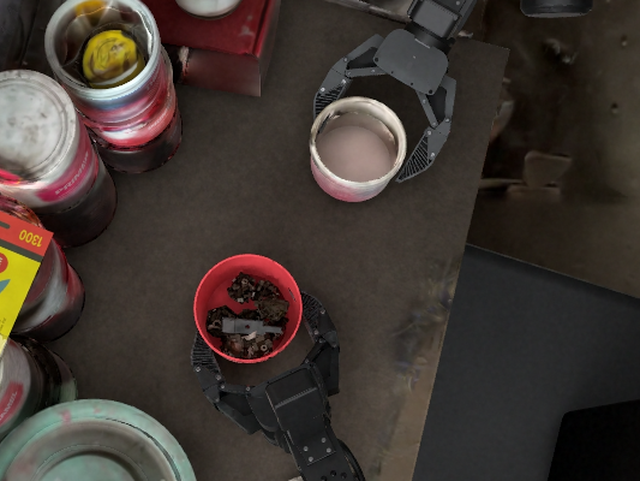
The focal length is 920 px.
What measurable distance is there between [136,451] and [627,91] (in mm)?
1319

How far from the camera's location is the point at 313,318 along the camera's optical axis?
37.63 inches

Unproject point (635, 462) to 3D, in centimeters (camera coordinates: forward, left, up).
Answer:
(106.7, -36.5, -25.6)

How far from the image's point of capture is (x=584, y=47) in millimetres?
1840

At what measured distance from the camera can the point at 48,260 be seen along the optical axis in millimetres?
845

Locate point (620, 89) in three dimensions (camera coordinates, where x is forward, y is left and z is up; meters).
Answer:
(1.822, -0.592, 0.297)

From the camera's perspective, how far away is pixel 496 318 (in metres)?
1.432

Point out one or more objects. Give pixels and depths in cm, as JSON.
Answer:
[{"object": "green lidded pot", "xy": [150, 423], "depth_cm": 88.5}]

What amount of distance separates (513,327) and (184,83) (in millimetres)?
665

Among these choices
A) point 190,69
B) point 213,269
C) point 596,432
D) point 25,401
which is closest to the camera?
point 25,401

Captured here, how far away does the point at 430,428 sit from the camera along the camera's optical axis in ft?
4.550

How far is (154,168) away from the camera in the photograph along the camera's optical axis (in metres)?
1.042

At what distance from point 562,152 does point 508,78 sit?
180 mm

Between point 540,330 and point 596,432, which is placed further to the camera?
point 540,330

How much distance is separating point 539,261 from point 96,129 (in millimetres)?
1060

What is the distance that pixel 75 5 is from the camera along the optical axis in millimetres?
856

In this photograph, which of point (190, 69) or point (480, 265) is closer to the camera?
point (190, 69)

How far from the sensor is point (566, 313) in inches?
56.70
